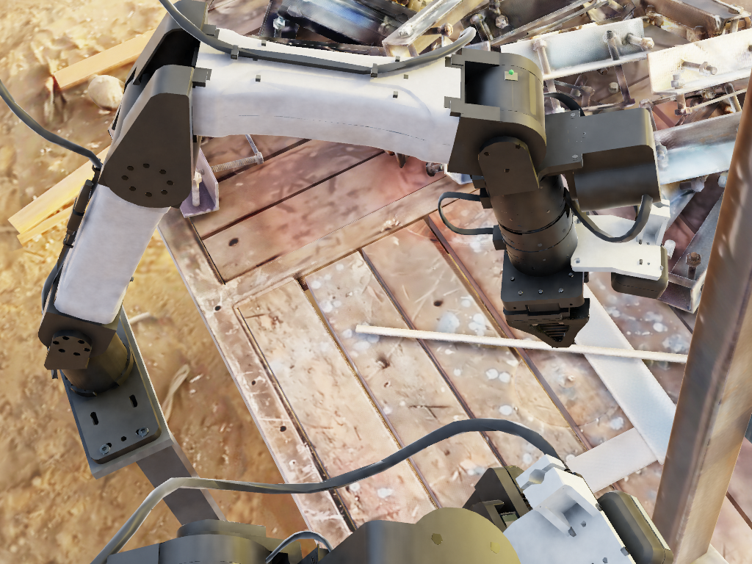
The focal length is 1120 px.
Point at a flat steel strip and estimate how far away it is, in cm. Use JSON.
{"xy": [634, 380], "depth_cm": 103.1}
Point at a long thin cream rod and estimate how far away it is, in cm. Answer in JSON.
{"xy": [528, 344], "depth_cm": 106.7}
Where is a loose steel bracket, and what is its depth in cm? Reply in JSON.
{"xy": [702, 60], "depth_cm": 110.6}
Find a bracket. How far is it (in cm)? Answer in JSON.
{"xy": [620, 36], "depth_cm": 121.5}
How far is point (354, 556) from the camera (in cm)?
45.3
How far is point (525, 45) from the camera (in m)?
1.194
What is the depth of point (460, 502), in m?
0.991
